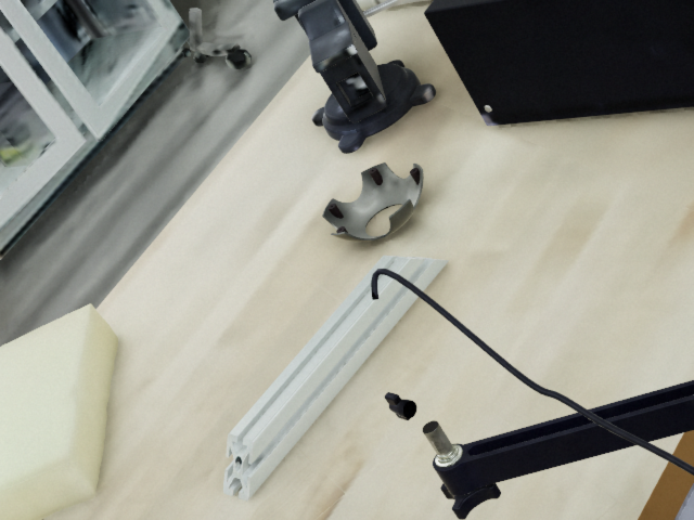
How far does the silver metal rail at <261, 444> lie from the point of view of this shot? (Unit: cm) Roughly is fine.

137 centimeters.

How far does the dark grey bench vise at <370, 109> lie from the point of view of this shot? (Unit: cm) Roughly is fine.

175 centimeters.

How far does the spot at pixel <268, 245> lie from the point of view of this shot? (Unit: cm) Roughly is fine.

170 centimeters.

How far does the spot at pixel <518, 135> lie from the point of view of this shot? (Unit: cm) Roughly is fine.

161 centimeters.

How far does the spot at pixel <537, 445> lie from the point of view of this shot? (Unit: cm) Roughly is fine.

102 centimeters.

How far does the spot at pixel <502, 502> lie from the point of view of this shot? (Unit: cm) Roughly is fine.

120 centimeters.

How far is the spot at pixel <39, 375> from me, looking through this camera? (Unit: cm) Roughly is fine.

162 centimeters.

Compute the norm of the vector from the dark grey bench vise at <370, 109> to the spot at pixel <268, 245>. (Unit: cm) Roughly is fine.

19 centimeters.

